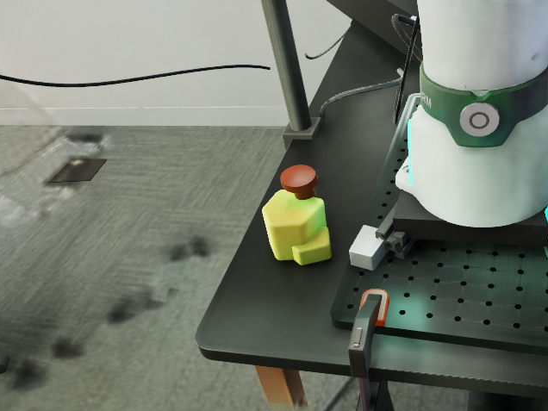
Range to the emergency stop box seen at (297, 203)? Approximately 25.7 inches
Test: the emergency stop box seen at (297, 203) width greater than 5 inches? No
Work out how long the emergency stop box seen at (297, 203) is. Approximately 4.3 inches
